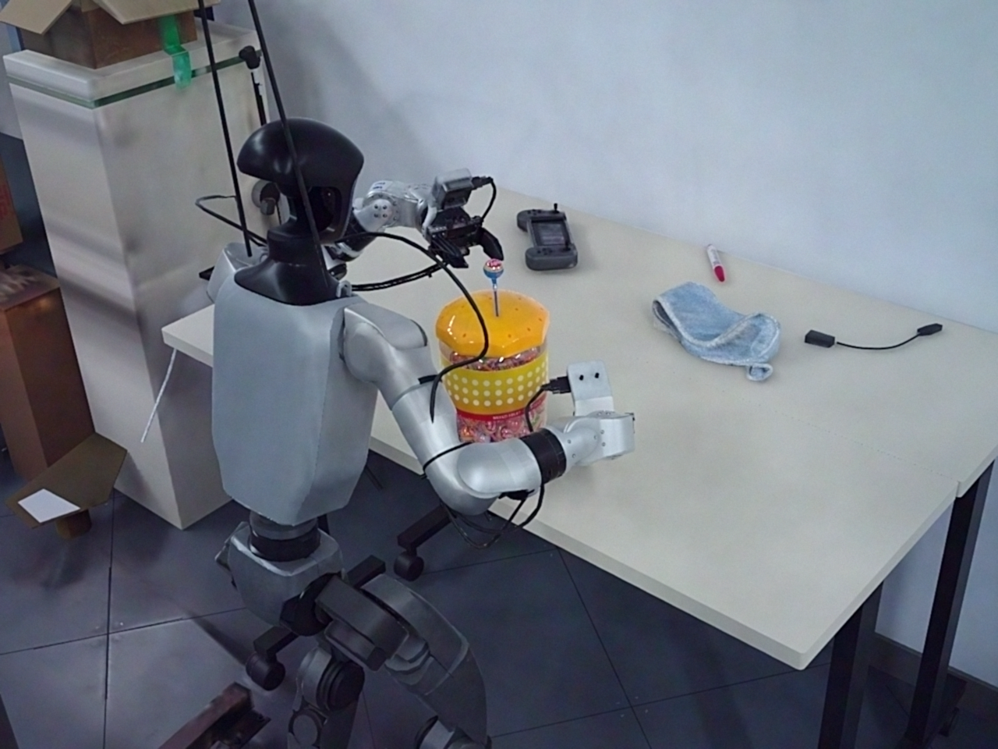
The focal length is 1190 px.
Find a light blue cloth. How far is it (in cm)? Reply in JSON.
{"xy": [702, 326], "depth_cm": 188.7}
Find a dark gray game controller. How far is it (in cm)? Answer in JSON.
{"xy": [545, 238], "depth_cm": 220.0}
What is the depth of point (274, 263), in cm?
139.9
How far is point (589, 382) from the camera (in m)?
1.485
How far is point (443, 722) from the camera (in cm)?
173.7
